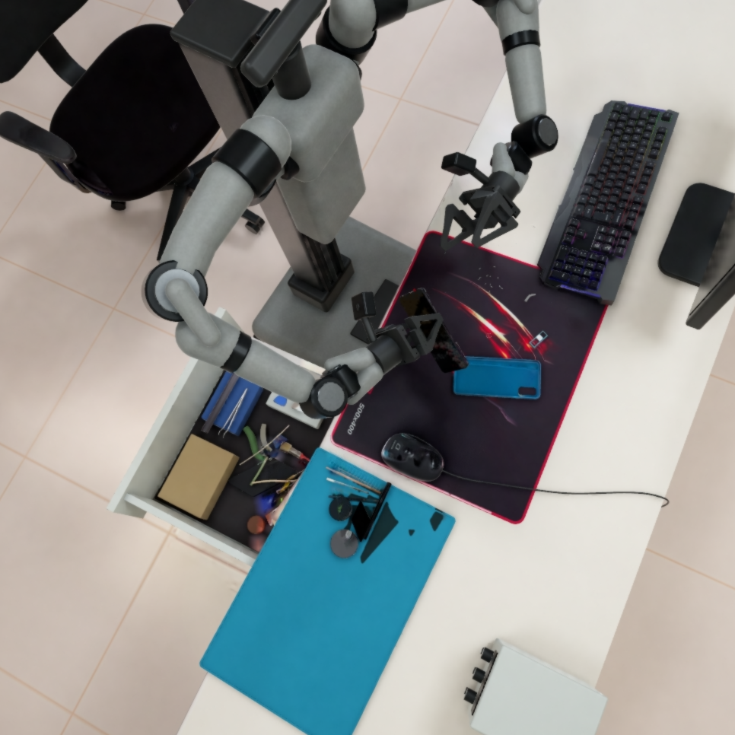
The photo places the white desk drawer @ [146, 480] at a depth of 1.5 meters.
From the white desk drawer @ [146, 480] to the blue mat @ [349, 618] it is 0.5 meters.
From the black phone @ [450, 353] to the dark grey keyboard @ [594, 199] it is 0.5 meters.
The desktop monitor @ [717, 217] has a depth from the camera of 1.4 meters.
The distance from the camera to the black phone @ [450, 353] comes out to 1.2 meters.
